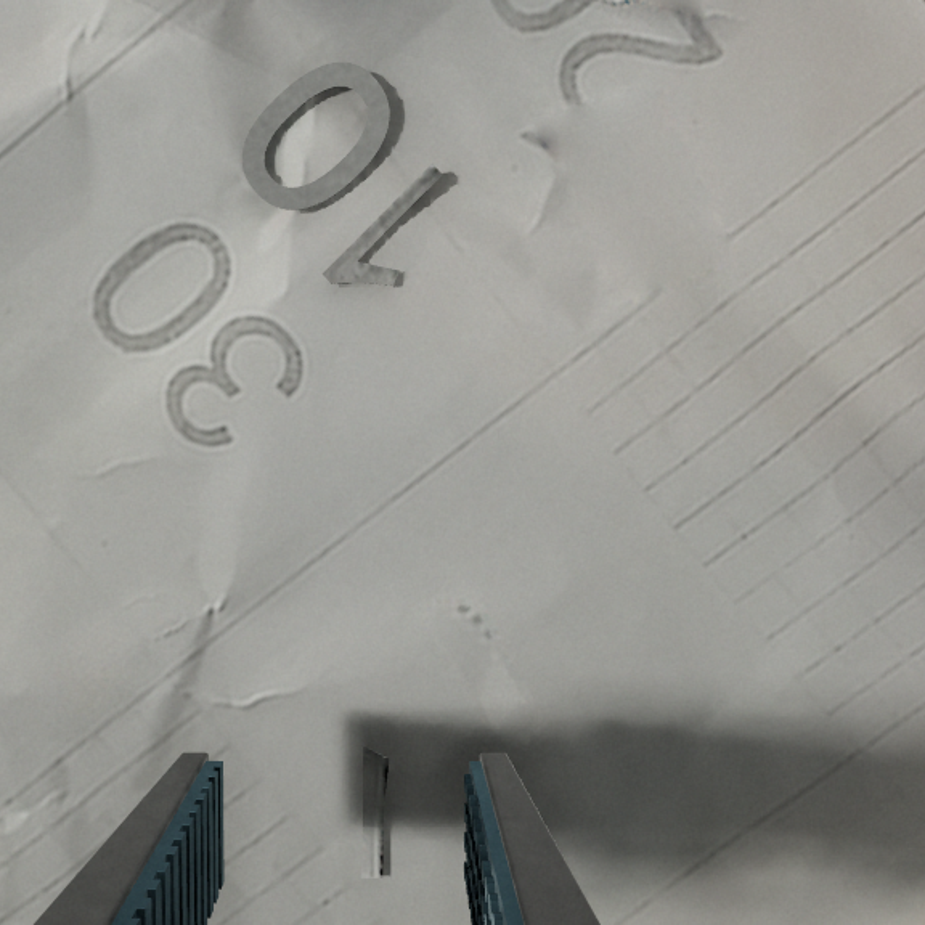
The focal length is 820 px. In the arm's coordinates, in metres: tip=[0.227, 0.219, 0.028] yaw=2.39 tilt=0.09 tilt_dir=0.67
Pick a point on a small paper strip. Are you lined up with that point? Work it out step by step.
Small paper strip: at (374, 831)
Where the gripper would land: (353, 749)
Error right in the picture ≈ 0.004 m
Error up in the picture ≈ -0.016 m
Picture right, in the arm's axes = (cos(yaw), sin(yaw)) = (cos(2.39), sin(2.39)) = (-0.731, 0.683)
Picture up, in the arm's axes = (-sin(yaw), cos(yaw)) = (-0.683, -0.731)
Move = error right × picture right + error up × picture up = 0.004 × (-0.731, 0.683) + (-0.016) × (-0.683, -0.731) = (0.008, 0.014) m
Goal = tip + move = (0.227, 0.219) + (0.008, 0.014) = (0.235, 0.233) m
Distance to move = √(0.008² + 0.014²) = 0.016 m
Lined up (within 0.02 m)? 0.016 < 0.02, so yes
